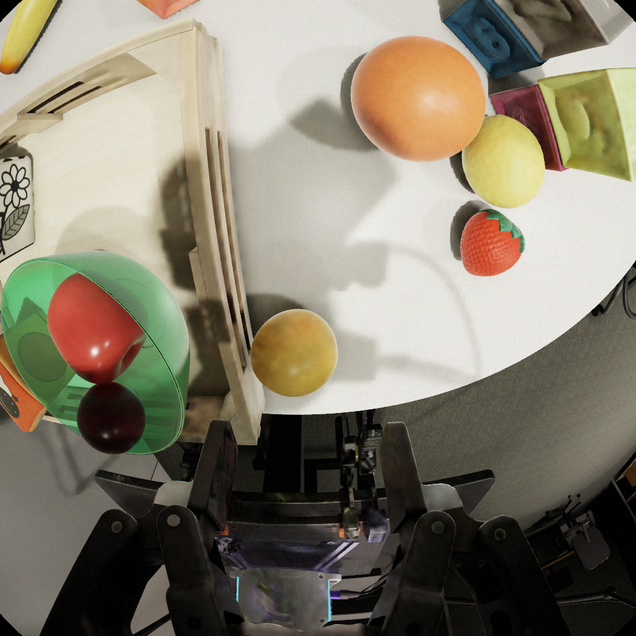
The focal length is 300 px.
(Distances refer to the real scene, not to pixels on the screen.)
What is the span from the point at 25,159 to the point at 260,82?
0.199m

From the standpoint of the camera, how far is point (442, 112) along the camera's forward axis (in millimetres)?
98

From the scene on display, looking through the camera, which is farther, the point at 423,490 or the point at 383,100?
the point at 383,100

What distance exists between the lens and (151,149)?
155 mm

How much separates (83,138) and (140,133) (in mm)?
53

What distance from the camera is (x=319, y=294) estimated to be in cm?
21.5

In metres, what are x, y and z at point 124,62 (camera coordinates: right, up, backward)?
(-0.106, 0.141, -0.096)

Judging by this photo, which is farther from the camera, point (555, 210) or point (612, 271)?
point (612, 271)

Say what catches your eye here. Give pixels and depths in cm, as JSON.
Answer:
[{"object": "yellow fruit", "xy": [286, 349], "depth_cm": 17.6}, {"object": "small red fruit", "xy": [480, 243], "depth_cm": 16.2}, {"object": "yellow toy lemon", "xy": [490, 169], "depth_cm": 13.2}, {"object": "dark red fruit", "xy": [115, 427], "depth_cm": 15.2}, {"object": "orange fruit", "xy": [418, 88], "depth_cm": 9.3}, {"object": "blue cube", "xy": [516, 51], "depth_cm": 9.7}]

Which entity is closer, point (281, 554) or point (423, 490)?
point (423, 490)

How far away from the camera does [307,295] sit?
0.707 ft

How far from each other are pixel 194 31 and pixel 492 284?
261 mm

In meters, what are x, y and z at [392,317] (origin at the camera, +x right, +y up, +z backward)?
(0.057, 0.000, -0.226)

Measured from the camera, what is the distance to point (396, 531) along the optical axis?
8.0cm

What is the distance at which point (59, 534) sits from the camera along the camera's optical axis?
0.605 meters

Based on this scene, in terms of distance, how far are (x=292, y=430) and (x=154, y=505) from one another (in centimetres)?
47.5

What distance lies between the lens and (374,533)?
0.869 feet

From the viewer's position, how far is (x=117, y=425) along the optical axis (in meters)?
0.153
